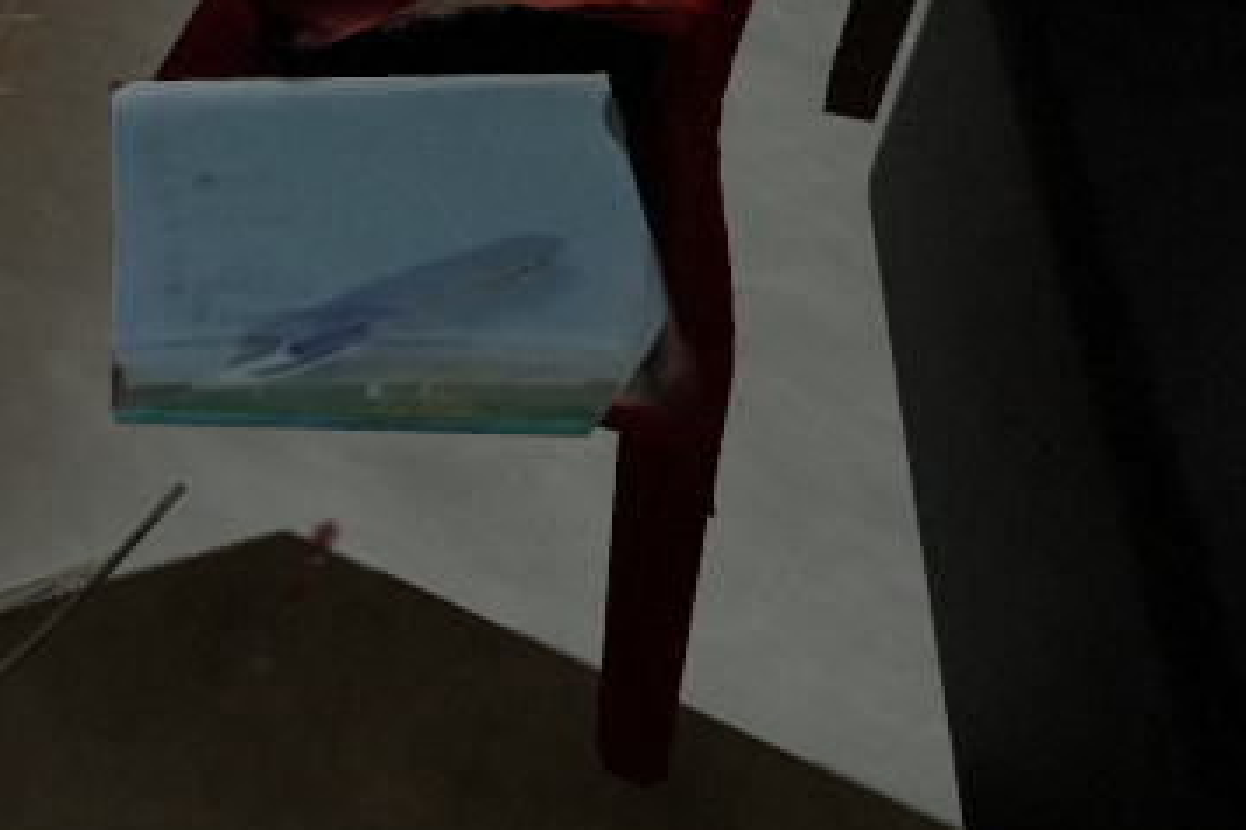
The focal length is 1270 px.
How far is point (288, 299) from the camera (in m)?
0.47
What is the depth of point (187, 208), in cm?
49.6
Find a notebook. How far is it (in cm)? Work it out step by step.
Location: (456, 232)
Edge pixels: (112, 255), (653, 255)
Apparent size = 653 - 112 = 541 px
Actual size: about 20.5 cm
Distance = focal length * actual size / apparent size = 1270 * 20.5 / 541 = 48.1 cm
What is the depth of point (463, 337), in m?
0.46
